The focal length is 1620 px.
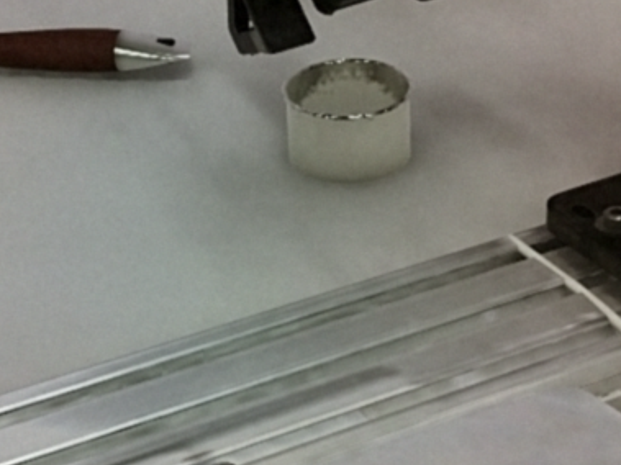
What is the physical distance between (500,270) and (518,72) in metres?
0.203

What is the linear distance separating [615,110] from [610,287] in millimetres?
172

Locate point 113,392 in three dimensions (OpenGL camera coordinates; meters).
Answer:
(-0.071, -0.058, -0.586)

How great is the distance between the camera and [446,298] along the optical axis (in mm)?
630

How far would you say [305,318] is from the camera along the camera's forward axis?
625mm

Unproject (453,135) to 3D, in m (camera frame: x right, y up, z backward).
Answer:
(0.067, 0.046, -0.768)

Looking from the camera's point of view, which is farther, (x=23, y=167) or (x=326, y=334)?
(x=23, y=167)

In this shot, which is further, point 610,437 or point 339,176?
point 339,176

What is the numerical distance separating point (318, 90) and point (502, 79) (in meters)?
0.105

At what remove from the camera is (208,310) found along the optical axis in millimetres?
650

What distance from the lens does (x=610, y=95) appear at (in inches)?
31.30

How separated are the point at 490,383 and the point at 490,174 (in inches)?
6.78

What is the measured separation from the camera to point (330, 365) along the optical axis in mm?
605

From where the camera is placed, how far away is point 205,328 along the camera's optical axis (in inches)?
25.17

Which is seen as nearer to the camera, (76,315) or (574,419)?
(574,419)

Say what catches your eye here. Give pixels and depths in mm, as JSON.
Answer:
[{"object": "round ring cutter", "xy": [361, 108], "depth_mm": 773}]

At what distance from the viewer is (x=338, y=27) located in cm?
87.9

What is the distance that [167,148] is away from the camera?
30.27 inches
